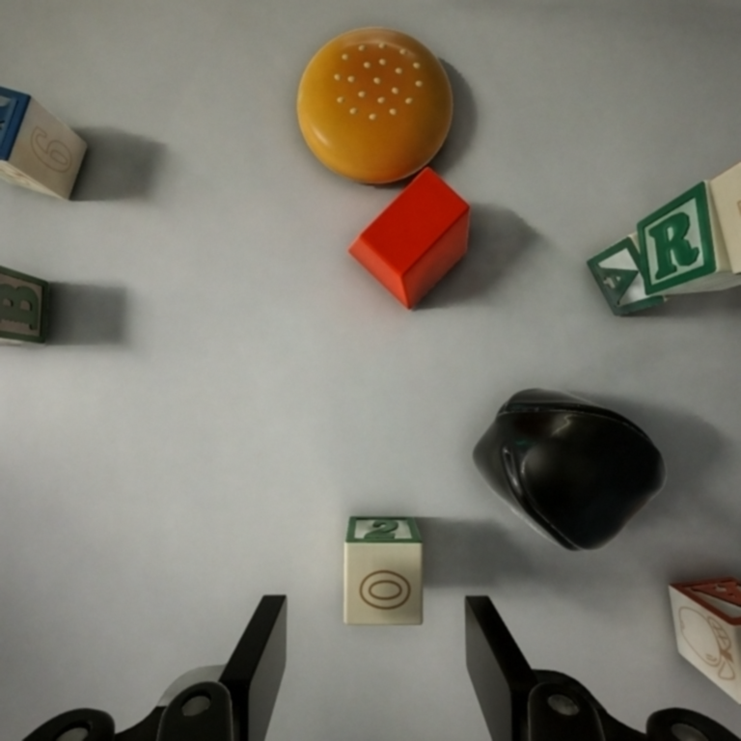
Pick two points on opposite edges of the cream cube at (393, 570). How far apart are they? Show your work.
Real size ≈ 2.9 cm
Opposite edges: (344, 570), (422, 570)
Apparent size = 422 − 344 = 78 px
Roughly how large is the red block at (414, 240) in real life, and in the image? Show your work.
Real size ≈ 4.8 cm
Opposite edges: (377, 280), (459, 195)
Apparent size = √((459 − 377)² + (280 − 195)²) = 118 px
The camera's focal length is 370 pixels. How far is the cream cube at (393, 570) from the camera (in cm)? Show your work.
Distance from the camera = focal length × real size ÷ apparent size = 370 × 2.9 ÷ 78 = 13.8 cm
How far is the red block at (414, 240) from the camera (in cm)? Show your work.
Distance from the camera = focal length × real size ÷ apparent size = 370 × 4.8 ÷ 118 = 15.1 cm
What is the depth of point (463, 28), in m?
0.182
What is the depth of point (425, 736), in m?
0.164
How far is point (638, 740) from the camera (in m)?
0.067
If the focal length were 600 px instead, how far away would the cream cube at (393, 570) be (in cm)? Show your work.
Distance from the camera = focal length × real size ÷ apparent size = 600 × 2.9 ÷ 78 = 22.3 cm
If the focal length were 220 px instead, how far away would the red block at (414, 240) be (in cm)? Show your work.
Distance from the camera = focal length × real size ÷ apparent size = 220 × 4.8 ÷ 118 = 8.9 cm
